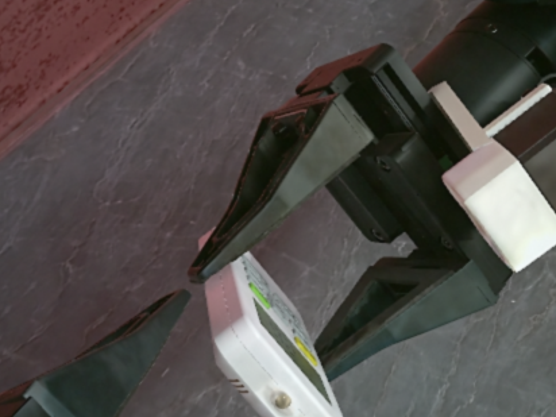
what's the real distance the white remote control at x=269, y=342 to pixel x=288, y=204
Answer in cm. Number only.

6.7

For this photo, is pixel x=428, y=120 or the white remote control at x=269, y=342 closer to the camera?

white remote control at x=269, y=342

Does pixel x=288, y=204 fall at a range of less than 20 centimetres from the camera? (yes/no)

No

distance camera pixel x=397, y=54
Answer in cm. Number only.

34.7

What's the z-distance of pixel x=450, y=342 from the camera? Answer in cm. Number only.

56.4

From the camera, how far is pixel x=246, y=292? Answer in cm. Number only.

31.9

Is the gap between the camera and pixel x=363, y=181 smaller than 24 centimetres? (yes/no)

No

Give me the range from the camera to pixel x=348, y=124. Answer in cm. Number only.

33.8

